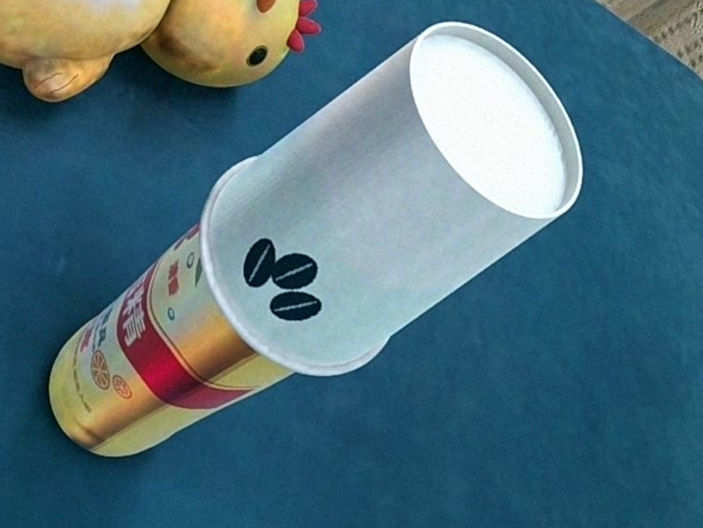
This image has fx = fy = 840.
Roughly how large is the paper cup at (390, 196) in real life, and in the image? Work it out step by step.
Actual span ≈ 10.5 cm
Edges: (226, 319), (545, 80)
Span in the image = √((545 − 226)² + (319 − 80)²) = 399 px
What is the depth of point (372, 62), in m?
0.577
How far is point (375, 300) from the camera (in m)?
0.209
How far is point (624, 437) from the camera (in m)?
0.553
